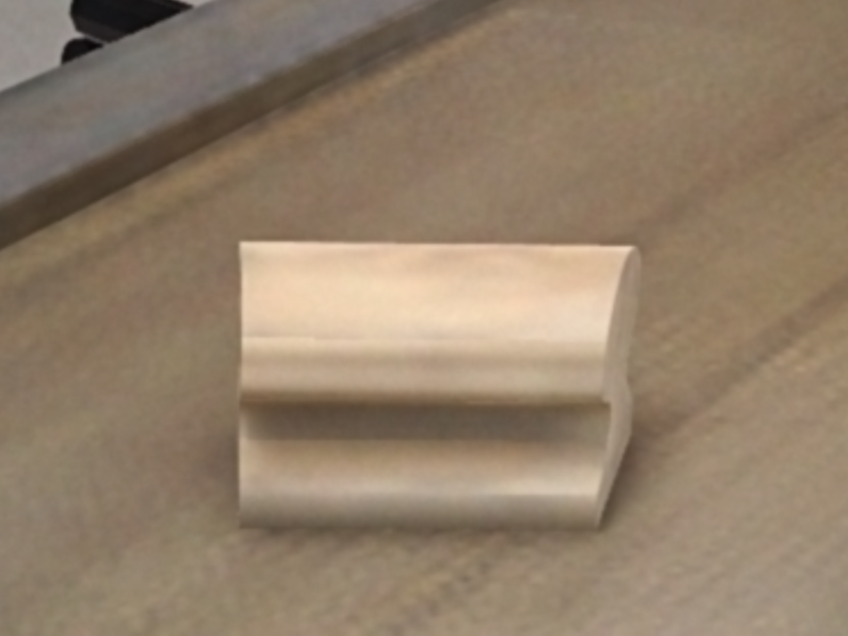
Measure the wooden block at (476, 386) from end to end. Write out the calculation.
Real size ≈ 5.2 cm
Edge pixels: (237, 384), (628, 388)
Size in the image = √((628 − 237)² + (388 − 384)²) = 391 px
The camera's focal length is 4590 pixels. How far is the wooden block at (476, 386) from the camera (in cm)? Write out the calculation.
Distance from the camera = focal length × real size ÷ size in the image = 4590 × 5.2 ÷ 391 = 61.0 cm
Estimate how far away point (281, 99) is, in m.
0.745
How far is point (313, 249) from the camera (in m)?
0.586
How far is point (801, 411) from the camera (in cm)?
62.1
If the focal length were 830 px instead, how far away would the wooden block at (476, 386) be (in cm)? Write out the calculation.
Distance from the camera = focal length × real size ÷ size in the image = 830 × 5.2 ÷ 391 = 11.0 cm
